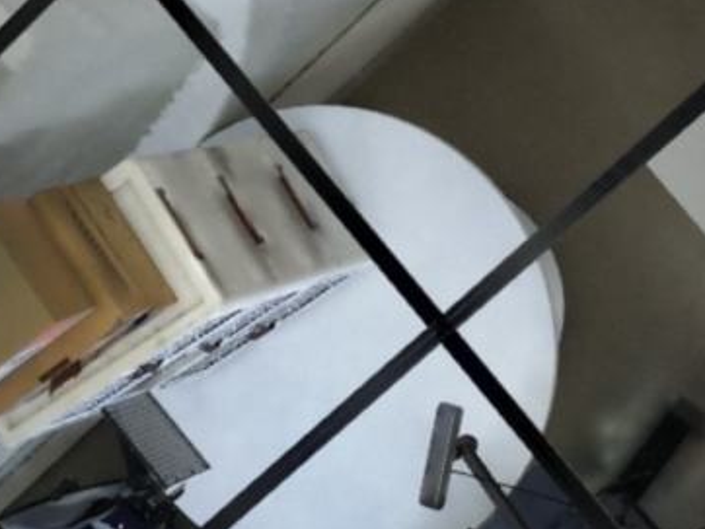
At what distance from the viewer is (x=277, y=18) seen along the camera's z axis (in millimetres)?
4914

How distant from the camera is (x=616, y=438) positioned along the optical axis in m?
5.839

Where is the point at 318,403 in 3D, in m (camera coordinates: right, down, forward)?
(-0.066, 0.268, 5.280)

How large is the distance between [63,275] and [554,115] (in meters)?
1.834

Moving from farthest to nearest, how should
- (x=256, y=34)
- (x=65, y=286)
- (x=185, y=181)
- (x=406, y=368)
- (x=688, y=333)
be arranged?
(x=688, y=333) → (x=256, y=34) → (x=185, y=181) → (x=65, y=286) → (x=406, y=368)

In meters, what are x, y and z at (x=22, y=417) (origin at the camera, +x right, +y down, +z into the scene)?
(-0.553, 0.256, 4.585)

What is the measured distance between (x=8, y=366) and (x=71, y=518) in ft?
4.486

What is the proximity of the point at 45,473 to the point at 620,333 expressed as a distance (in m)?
1.404

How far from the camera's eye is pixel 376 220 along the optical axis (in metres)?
5.201

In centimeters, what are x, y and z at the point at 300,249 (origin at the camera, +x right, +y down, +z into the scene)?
(-9.1, -2.6, 485.1)

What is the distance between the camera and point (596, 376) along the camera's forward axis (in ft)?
19.159

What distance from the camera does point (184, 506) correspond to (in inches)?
212.51

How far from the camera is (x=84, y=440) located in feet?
20.531

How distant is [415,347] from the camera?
3.130m

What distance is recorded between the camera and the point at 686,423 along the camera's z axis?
573.5 centimetres

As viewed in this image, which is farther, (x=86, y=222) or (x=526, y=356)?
(x=526, y=356)

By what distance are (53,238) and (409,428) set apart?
116.0 centimetres

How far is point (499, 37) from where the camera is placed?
229.80 inches

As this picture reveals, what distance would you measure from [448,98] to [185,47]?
52.43 inches

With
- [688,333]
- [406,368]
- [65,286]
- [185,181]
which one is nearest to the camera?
[406,368]

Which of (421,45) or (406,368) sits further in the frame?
(421,45)

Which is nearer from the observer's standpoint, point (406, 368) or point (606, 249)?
point (406, 368)

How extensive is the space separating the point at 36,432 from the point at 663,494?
67.95 inches
